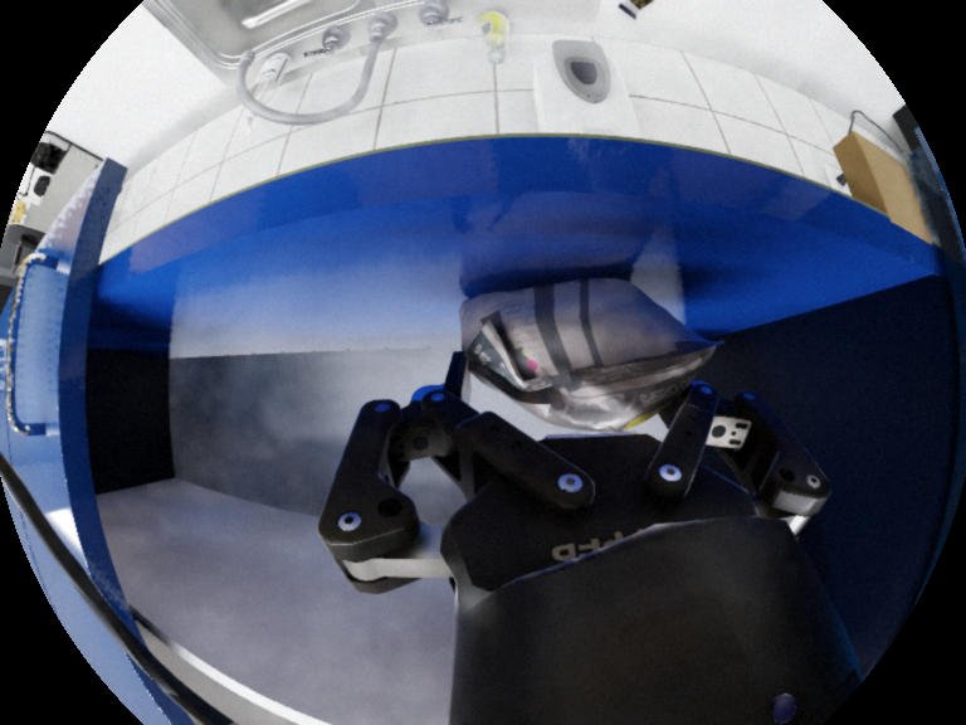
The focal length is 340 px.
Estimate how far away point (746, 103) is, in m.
0.401
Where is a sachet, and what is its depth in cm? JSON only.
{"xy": [527, 353], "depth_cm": 14.1}
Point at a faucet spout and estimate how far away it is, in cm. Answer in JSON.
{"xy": [238, 82], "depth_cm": 27.5}
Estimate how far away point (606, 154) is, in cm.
7.2
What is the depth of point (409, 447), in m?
0.112
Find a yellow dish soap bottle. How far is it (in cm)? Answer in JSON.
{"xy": [488, 27], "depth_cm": 39.8}
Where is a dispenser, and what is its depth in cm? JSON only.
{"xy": [590, 69], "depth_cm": 32.3}
